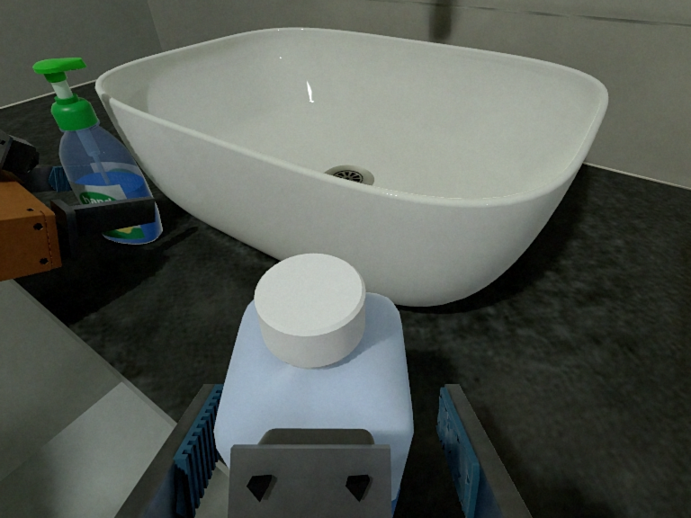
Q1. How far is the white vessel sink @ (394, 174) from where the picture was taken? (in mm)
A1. Approx. 449 mm

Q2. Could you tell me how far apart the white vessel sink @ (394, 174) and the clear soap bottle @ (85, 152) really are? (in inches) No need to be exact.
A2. Approx. 12 in

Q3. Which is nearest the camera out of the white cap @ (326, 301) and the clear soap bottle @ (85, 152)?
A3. The white cap

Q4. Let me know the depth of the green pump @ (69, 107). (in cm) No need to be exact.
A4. Approx. 30 cm

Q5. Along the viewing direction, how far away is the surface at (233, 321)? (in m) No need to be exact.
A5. Approx. 0.31 m

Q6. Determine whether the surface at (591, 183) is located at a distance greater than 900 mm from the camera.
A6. No

